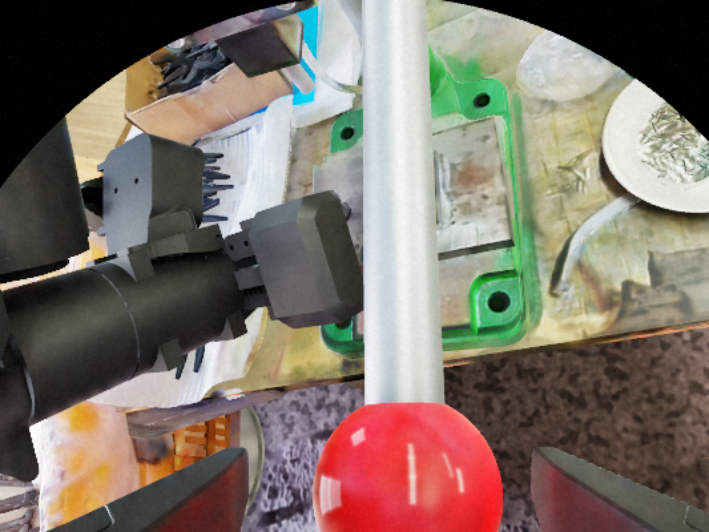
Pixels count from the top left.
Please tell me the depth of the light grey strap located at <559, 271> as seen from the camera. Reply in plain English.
The light grey strap located at <559, 271> lies at roughly 0.397 meters from the camera.
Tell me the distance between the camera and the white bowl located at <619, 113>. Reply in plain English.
From the lens, the white bowl located at <619, 113> is about 0.405 meters away.
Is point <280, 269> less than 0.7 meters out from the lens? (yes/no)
yes
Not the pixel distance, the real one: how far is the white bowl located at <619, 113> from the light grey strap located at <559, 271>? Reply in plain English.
The real-world distance between the white bowl located at <619, 113> and the light grey strap located at <559, 271> is approximately 0.124 meters.
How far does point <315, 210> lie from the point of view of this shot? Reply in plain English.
Point <315, 210> lies at roughly 0.260 meters from the camera.
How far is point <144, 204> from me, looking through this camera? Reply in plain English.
The depth of point <144, 204> is 0.280 meters.
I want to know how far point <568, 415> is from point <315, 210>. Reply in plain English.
Measured point to point, point <568, 415> and point <315, 210> are 0.736 meters apart.
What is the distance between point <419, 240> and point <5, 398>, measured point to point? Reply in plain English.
As the crow flies, point <419, 240> to point <5, 398> is 0.187 meters.
